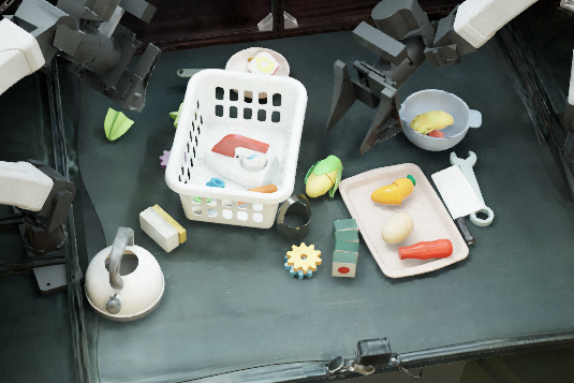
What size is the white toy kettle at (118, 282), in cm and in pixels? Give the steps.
Physical span ≈ 12.3 cm
Edges: (90, 305), (153, 255)
Span in pixels = √((153 - 90)² + (305 - 255)²) = 80 px
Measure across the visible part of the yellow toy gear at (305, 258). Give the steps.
Physical span ≈ 4.7 cm
Edges: (288, 258), (318, 258)
Span in pixels = 318 - 288 = 30 px
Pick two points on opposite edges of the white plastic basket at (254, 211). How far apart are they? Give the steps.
Physical span ≈ 26.8 cm
Edges: (222, 223), (246, 72)
Span in pixels = √((246 - 222)² + (223 - 72)²) = 153 px
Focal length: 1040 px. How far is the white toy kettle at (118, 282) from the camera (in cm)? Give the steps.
Distance from the camera = focal length × physical span / span in pixels = 1040 × 12.3 / 80 = 159.9 cm
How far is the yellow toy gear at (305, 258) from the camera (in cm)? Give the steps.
Distance from the camera = focal length × physical span / span in pixels = 1040 × 4.7 / 30 = 162.9 cm
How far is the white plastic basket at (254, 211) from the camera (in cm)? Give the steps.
Distance from the camera = focal length × physical span / span in pixels = 1040 × 26.8 / 153 = 182.2 cm
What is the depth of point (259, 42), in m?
1.98
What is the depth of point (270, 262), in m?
1.67
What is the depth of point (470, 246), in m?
1.68
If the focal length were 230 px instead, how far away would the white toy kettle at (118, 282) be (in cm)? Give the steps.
Distance from the camera = focal length × physical span / span in pixels = 230 × 12.3 / 80 = 35.4 cm
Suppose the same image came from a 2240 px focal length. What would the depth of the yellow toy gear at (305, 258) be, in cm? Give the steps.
Distance from the camera = focal length × physical span / span in pixels = 2240 × 4.7 / 30 = 350.9 cm
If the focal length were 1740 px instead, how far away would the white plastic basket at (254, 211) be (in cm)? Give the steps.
Distance from the camera = focal length × physical span / span in pixels = 1740 × 26.8 / 153 = 304.8 cm
